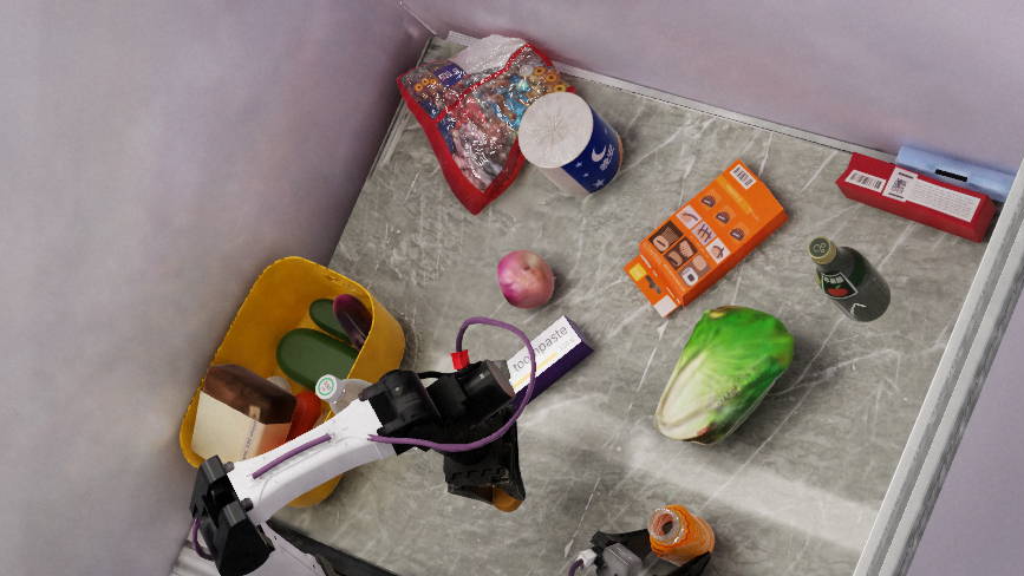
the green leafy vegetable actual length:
0.18 metres
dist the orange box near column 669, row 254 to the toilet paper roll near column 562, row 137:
0.20 metres
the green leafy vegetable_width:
0.11 metres
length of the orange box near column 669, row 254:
0.21 metres
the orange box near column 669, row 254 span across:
0.10 metres
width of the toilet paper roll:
0.15 metres
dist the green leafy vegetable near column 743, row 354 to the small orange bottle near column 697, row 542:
0.23 metres
